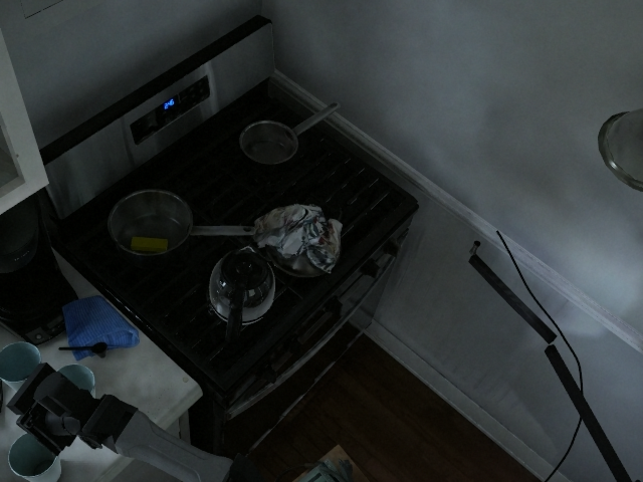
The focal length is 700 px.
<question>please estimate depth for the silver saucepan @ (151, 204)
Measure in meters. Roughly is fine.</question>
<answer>1.7</answer>
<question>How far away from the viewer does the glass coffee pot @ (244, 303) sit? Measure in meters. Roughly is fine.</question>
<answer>1.5</answer>
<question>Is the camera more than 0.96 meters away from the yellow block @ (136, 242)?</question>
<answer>Yes.</answer>
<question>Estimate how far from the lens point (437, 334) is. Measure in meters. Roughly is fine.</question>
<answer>2.4</answer>
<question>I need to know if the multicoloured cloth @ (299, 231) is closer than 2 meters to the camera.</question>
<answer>Yes.</answer>
